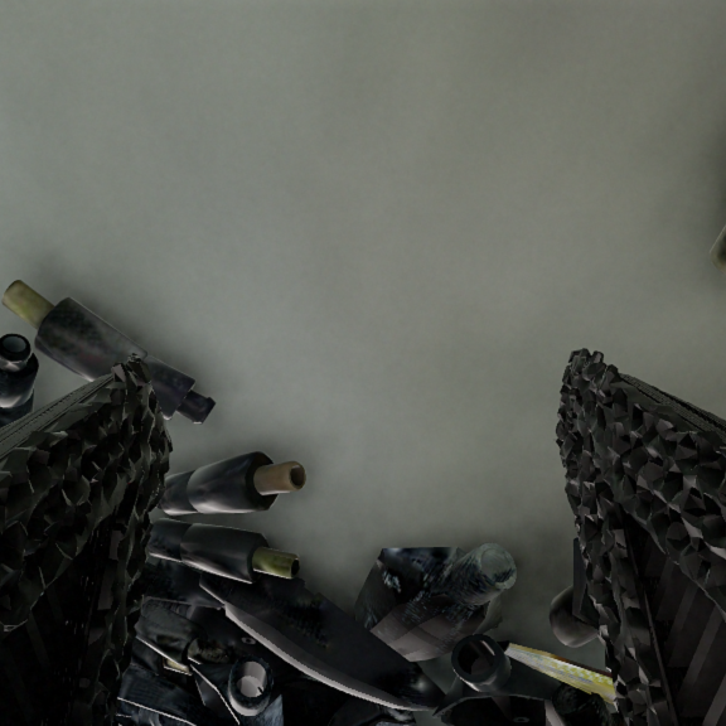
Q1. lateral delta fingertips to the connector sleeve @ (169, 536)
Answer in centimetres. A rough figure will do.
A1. left by 7 cm

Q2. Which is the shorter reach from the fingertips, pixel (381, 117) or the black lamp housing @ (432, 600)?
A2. pixel (381, 117)

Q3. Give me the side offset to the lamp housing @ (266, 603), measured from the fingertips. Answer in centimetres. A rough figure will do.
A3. left by 3 cm

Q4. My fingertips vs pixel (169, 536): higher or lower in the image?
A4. higher

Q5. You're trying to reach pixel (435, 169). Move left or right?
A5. right

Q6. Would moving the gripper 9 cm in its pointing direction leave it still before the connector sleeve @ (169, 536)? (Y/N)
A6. Y

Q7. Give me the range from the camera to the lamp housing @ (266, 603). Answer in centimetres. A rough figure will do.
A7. 28 cm

